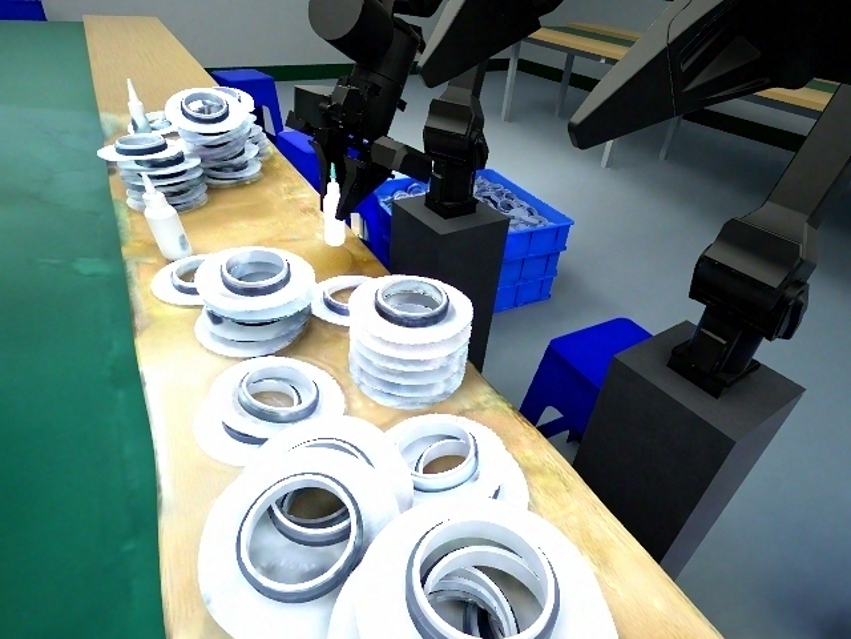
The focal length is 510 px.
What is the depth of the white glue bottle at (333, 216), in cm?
60.2
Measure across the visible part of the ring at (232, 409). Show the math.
True size ≈ 10.8 cm
Edges: (215, 413), (329, 376)
Size in the image = √((329 − 215)² + (413 − 376)²) = 120 px
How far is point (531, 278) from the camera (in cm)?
174.9
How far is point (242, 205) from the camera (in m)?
0.788
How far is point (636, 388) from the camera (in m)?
0.542
